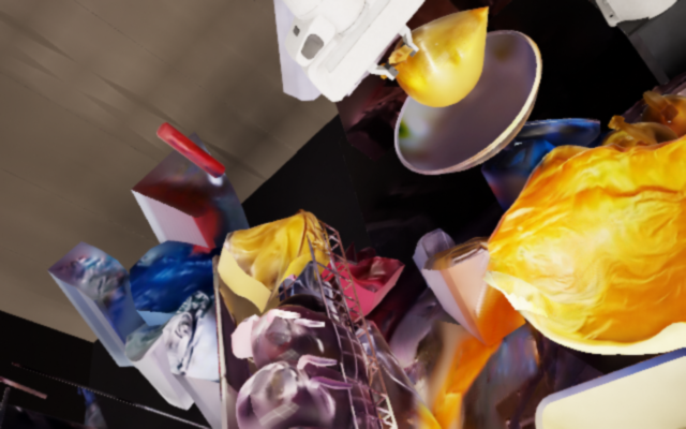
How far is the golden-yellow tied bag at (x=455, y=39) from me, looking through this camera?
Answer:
approx. 0.873 meters
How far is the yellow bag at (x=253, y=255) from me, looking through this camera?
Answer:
approx. 1.055 meters
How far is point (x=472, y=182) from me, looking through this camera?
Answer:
approx. 2.158 meters
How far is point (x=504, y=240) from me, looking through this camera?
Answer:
approx. 0.926 meters
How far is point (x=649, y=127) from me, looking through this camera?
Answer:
approx. 1.004 meters
